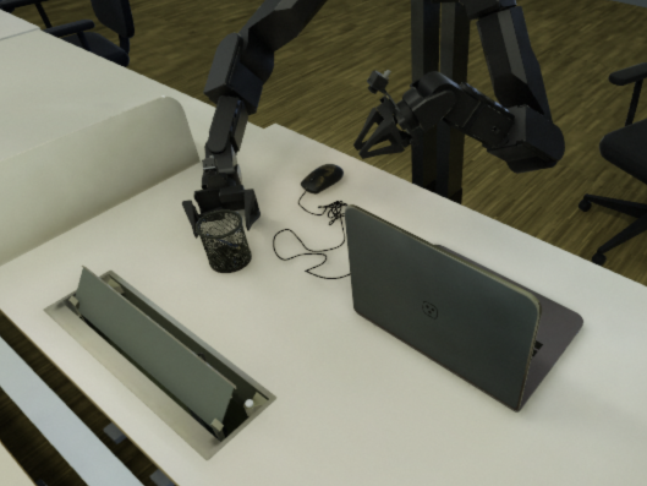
The nearer to the camera, of the white desk divider @ (83, 164) and the dark grey laptop @ (394, 282), is the dark grey laptop.
The black mesh pen cup @ (224, 261) lies at roughly 1.18 meters from the camera.
The range from the camera to the point at (525, 399) is 0.81 meters.
The camera's distance to the point at (184, 241) comes out to 1.25 meters.
Ranking the point at (235, 333) and the point at (219, 105) by depth, the farther comes out as the point at (219, 105).
Judging by eye, the point at (530, 217) is 2.45 meters from the camera.
The black mesh pen cup @ (224, 261) and the dark grey laptop @ (394, 282) are 0.44 meters apart.
